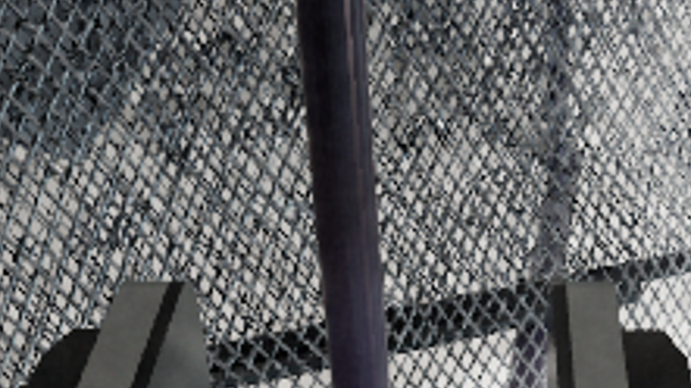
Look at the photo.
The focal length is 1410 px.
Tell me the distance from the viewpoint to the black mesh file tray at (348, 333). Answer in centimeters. 16.3 cm, roughly.
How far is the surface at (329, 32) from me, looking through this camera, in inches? The camera is 5.7 in from the surface at (329, 32).
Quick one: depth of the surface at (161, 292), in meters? The depth is 0.147 m.
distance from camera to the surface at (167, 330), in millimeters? Depth: 142 mm.
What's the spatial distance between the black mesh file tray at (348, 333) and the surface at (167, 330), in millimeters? That's roughly 27 mm.
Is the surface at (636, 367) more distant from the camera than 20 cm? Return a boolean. False
